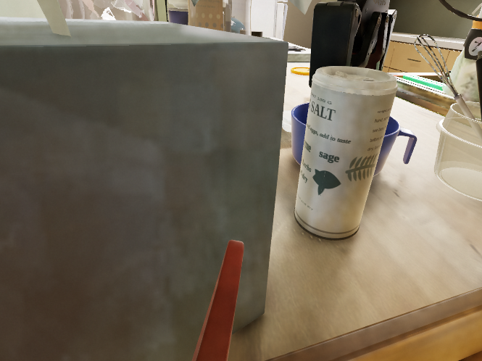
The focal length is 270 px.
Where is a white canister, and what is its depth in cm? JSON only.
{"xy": [343, 158], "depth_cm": 16.0}
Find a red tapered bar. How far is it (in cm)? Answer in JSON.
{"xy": [216, 349], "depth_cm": 3.1}
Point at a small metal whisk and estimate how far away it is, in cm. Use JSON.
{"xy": [463, 106], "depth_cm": 26.1}
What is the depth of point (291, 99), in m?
0.501
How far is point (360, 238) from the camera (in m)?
0.192
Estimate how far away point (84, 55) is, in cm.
5.3
